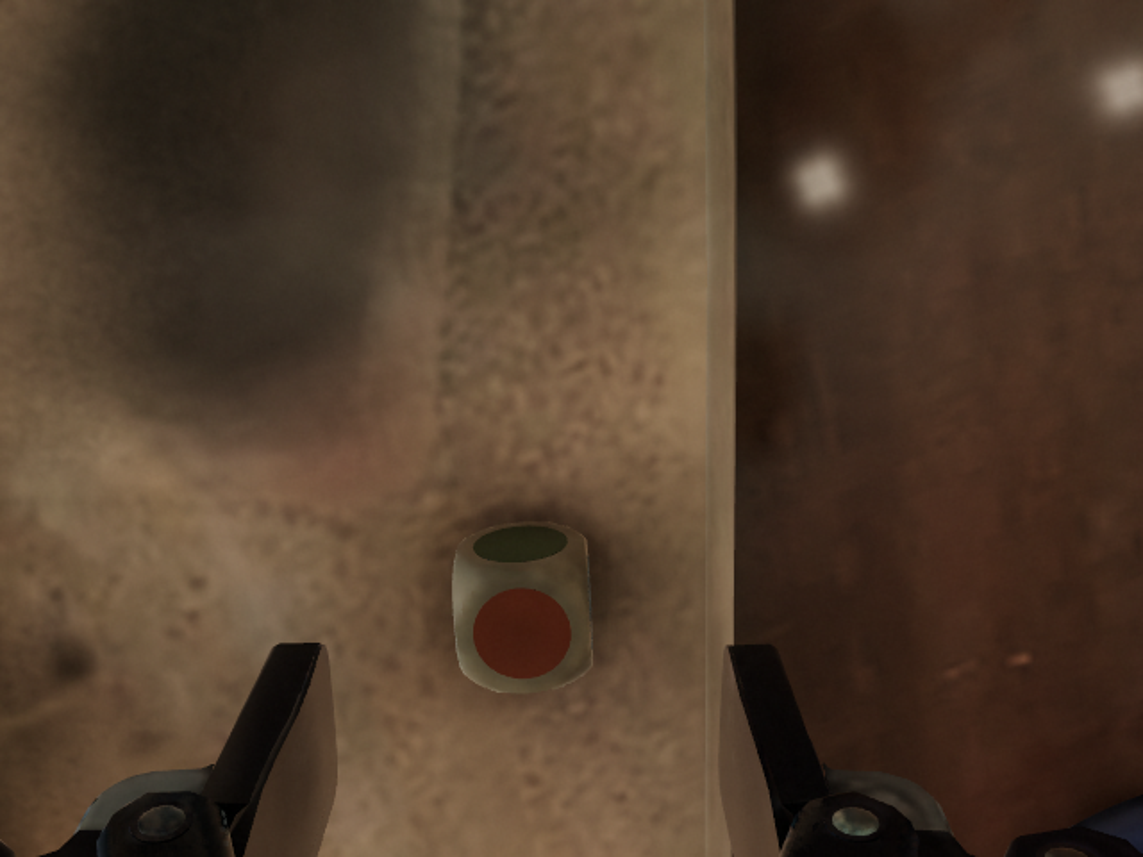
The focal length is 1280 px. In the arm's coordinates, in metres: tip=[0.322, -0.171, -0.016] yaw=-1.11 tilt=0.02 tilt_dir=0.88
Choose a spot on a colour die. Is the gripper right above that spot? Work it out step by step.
Colour die: pixel (540, 611)
Spot straight below the gripper: (535, 624)
Error right in the picture ≈ 0.001 m
Error up in the picture ≈ 0.002 m
Picture right, in the arm's axes = (cos(yaw), sin(yaw)) = (cos(-1.11), sin(-1.11)) = (0.445, -0.896)
Picture up, in the arm's axes = (-sin(yaw), cos(yaw)) = (0.896, 0.445)
Move = error right × picture right + error up × picture up = 0.001 × (0.445, -0.896) + 0.002 × (0.896, 0.445) = (0.002, 0.000) m
Target = tip + move = (0.322, -0.171) + (0.002, 0.000) = (0.324, -0.171) m
Length of the move = √(0.002² + 0.000²) = 0.002 m
Lined up (within 0.02 m)? 0.002 < 0.02, so yes
